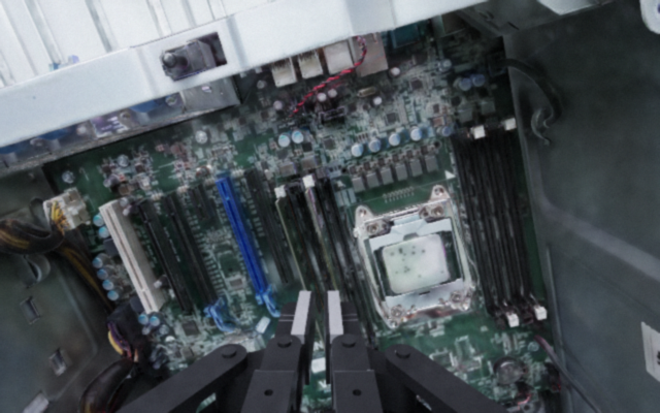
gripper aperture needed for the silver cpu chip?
Around 0.05 m across.
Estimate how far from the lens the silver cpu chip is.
The depth is 0.30 m.
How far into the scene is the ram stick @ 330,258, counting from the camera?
Roughly 0.28 m from the viewpoint.
